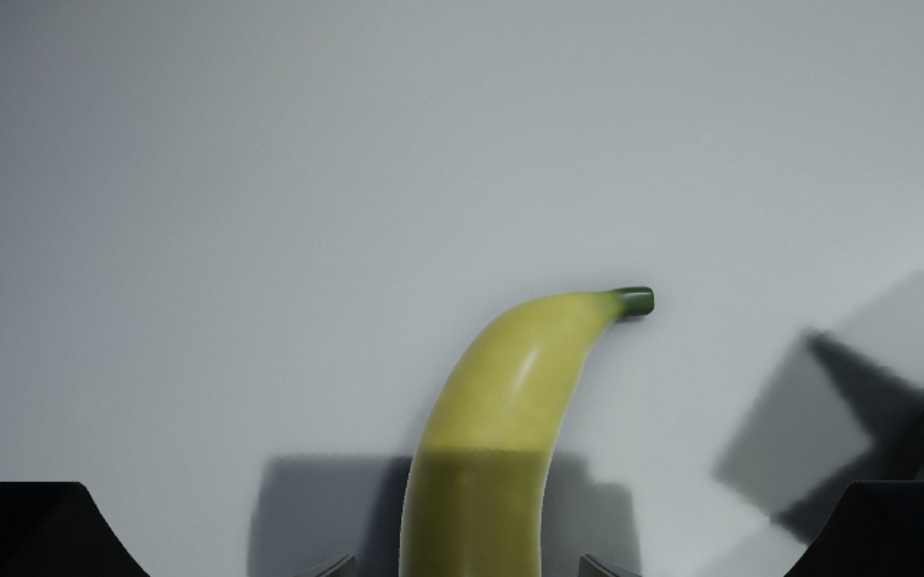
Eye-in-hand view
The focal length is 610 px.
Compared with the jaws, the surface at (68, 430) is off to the left.
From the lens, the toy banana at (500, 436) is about 6.2 inches away.
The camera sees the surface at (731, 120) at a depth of 9.0 inches.
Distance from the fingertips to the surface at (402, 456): 2.0 inches.
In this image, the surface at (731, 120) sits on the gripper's right.
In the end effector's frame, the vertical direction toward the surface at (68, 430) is down.
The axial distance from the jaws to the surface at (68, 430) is 2.6 inches.
